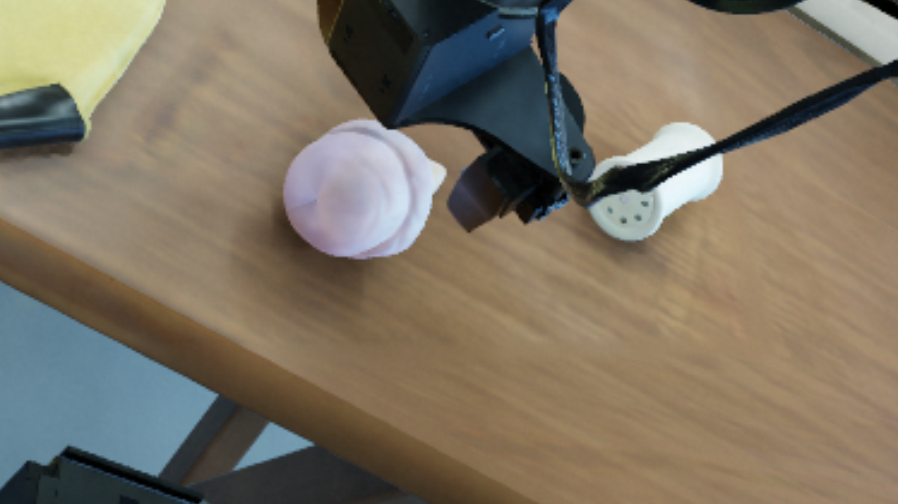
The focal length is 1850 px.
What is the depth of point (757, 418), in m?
0.638
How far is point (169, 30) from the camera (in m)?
0.581
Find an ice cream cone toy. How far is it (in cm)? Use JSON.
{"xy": [378, 176], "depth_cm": 53.3}
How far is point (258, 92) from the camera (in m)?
0.588
